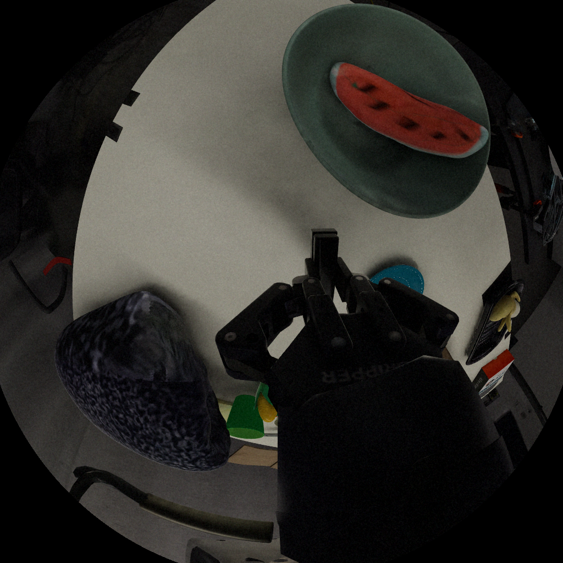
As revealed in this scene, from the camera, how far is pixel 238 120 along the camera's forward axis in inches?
5.88

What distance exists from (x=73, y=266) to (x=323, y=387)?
39.3cm

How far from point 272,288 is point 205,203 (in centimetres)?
13.0

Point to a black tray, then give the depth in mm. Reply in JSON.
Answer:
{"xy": [481, 343], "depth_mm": 346}

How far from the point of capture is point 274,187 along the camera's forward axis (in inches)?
7.31

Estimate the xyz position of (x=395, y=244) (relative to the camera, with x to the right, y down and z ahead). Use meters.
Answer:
(0.135, -0.043, 0.217)

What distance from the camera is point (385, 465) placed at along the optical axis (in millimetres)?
25

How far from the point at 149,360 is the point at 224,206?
0.176m

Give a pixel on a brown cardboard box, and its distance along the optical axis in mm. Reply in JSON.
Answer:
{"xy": [248, 454], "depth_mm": 252}

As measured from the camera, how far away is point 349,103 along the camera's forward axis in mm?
116

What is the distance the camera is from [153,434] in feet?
0.508

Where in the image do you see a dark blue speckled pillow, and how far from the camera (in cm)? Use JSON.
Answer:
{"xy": [117, 385], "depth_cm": 15.4}

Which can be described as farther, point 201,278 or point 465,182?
point 201,278

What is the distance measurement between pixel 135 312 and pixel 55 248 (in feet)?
2.785

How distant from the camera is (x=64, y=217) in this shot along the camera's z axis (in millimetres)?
431

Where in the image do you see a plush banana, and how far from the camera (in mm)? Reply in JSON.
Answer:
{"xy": [507, 305], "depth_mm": 236}

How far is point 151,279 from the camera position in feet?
0.767

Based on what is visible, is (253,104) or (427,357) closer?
(427,357)

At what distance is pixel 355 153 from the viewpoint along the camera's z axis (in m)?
0.160

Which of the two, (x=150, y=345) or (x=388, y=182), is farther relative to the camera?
(x=150, y=345)

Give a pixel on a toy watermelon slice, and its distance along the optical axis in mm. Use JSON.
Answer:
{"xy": [358, 97], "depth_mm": 107}

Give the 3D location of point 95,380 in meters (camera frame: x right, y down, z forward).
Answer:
(-0.220, 0.117, 0.153)
